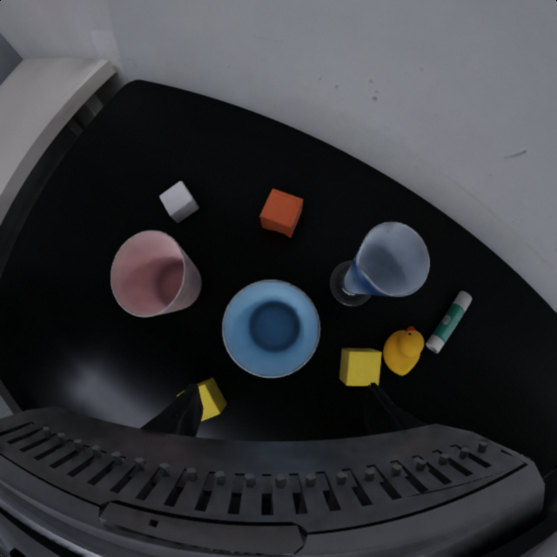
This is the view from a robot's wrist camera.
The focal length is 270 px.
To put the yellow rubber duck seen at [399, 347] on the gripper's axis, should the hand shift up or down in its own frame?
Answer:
It's down.
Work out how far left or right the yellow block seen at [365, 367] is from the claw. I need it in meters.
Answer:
About 0.081 m right, I think.
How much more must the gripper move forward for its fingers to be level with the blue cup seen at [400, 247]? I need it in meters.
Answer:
About 0.075 m along the axis.
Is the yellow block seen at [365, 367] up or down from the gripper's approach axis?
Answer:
Move down.
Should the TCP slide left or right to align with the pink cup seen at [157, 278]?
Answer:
Left, as far as I can tell.
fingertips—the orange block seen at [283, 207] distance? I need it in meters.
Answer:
About 0.187 m straight-line.
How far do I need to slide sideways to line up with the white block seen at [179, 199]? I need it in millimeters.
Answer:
Close to 114 mm left.
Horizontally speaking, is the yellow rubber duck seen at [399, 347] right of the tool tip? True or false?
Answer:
true
